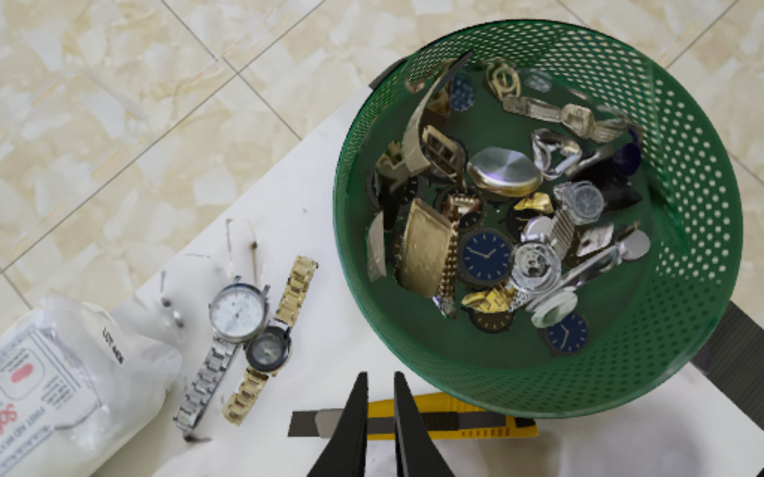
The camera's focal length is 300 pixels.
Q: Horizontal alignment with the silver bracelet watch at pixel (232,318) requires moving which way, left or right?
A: left
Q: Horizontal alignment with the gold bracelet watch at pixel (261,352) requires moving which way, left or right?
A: left
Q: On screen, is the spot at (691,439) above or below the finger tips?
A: below
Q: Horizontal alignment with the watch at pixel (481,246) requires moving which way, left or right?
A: right
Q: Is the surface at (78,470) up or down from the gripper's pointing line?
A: down
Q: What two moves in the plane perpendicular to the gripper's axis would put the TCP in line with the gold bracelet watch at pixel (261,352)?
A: 8.2 cm left, then 5.7 cm down
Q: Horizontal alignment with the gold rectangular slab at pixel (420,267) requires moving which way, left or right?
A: right
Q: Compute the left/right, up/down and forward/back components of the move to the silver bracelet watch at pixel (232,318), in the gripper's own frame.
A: 9.9 cm left, then 3.2 cm down, then 6.9 cm forward
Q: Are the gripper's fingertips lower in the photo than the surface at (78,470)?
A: no
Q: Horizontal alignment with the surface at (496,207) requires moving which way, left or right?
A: right
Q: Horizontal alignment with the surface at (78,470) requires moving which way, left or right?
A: left
